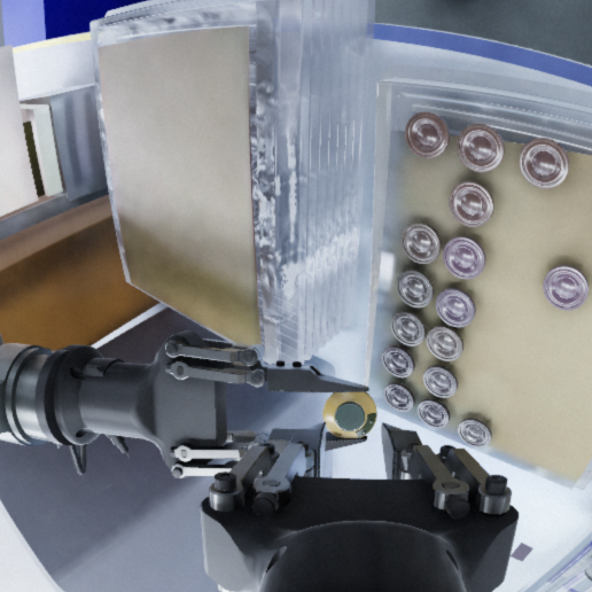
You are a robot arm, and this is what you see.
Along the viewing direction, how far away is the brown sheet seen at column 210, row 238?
It's 38.4 centimeters away.
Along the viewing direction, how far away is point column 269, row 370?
It's 25.8 centimeters away.
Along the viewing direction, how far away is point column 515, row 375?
It's 33.1 centimeters away.
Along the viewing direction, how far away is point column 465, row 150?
It's 27.4 centimeters away.
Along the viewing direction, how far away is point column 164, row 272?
It's 46.1 centimeters away.
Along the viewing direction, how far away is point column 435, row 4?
It's 67.4 centimeters away.
